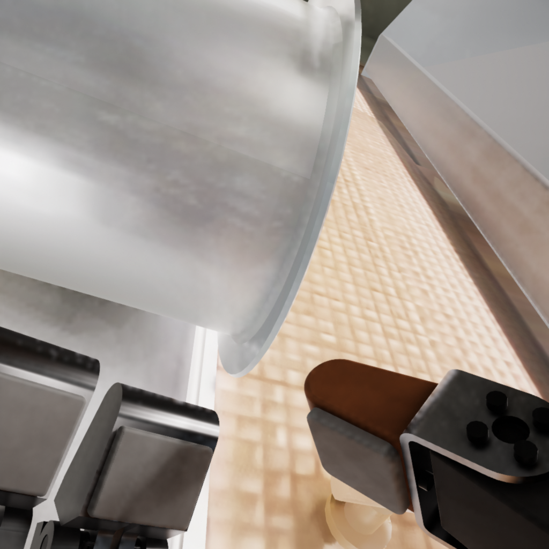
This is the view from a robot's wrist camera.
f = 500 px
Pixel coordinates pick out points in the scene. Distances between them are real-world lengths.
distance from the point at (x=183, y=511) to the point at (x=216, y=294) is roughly 91mm
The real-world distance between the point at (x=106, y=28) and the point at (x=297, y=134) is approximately 72mm.
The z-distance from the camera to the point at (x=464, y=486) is 94mm.
